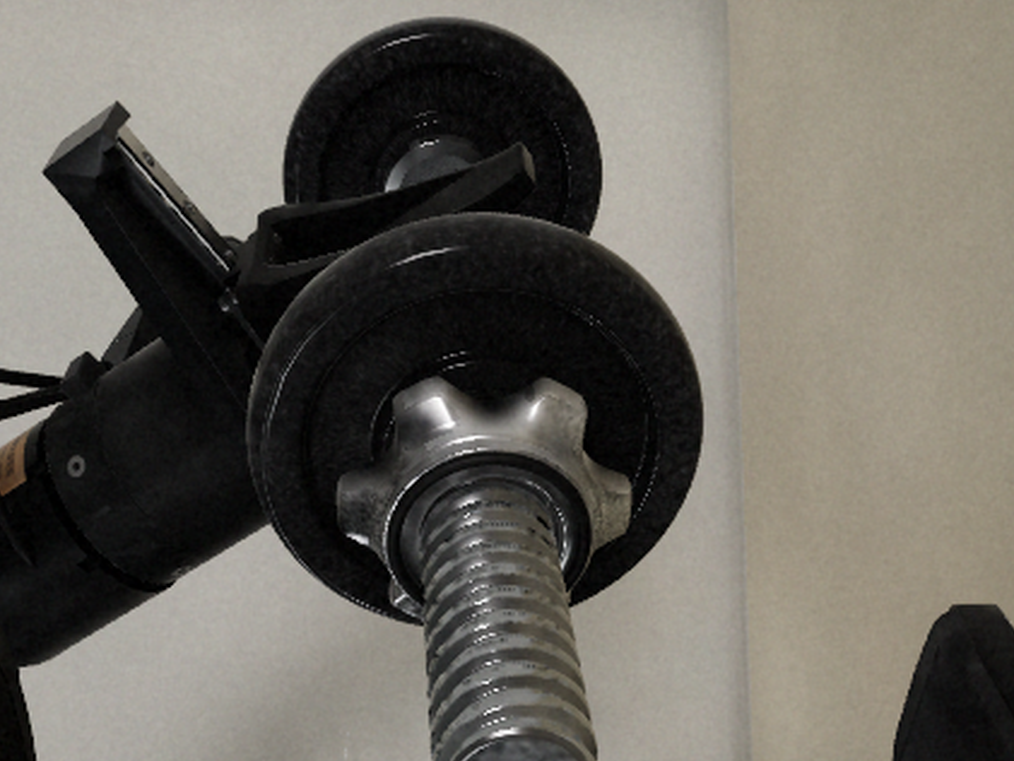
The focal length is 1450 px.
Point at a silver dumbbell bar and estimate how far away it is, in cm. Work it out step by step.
Pixel: (487, 593)
Endpoints: (426, 663), (580, 655)
Size in pixels = sqrt((580 - 426)^2 + (663 - 655)^2) = 154 px
Physical size ≈ 2.4 cm
Depth = focal length * physical size / size in pixels = 1450 * 2.4 / 154 = 22.6 cm
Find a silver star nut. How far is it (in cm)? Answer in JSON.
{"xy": [579, 490], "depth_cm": 25.9}
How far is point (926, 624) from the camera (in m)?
0.69
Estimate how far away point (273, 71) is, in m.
1.04
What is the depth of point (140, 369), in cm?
37.1
